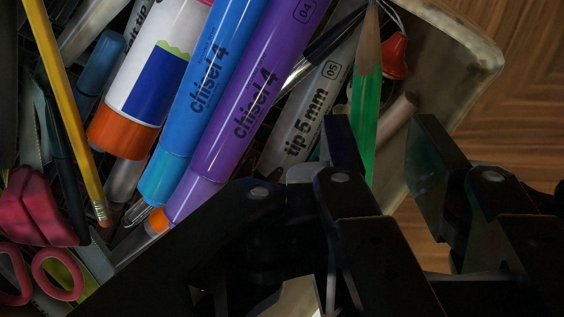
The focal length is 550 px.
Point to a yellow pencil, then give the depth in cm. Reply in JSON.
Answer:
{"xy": [65, 97], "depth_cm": 21.6}

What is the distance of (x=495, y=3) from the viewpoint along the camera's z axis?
25.9 cm

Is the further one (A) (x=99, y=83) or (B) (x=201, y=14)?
(A) (x=99, y=83)

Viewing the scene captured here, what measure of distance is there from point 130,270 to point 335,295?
0.122ft

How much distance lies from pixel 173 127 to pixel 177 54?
1.35 inches

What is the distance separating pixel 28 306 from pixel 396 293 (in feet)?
0.850

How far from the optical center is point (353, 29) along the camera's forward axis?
0.639ft

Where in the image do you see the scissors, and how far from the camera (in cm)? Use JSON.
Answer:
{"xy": [38, 208], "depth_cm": 25.2}

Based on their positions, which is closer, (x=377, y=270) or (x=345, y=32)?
(x=377, y=270)

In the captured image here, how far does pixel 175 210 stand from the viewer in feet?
0.685

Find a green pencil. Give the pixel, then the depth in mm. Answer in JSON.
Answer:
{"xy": [372, 65], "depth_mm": 159}

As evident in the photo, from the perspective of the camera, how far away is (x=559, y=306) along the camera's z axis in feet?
0.261

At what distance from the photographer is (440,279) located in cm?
9.5

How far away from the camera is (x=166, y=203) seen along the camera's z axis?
0.717 ft

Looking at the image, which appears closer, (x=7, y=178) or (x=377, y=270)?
(x=377, y=270)

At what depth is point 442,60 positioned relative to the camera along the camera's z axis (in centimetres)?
19.4

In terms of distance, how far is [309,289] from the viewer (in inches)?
8.75

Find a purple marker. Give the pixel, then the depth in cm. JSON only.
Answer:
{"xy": [262, 81], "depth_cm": 19.0}

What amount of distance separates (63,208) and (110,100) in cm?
9.9

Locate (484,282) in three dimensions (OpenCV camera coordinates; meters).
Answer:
(0.035, 0.022, 0.095)

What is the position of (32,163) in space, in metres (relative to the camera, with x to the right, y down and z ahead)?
(-0.112, 0.002, 0.246)
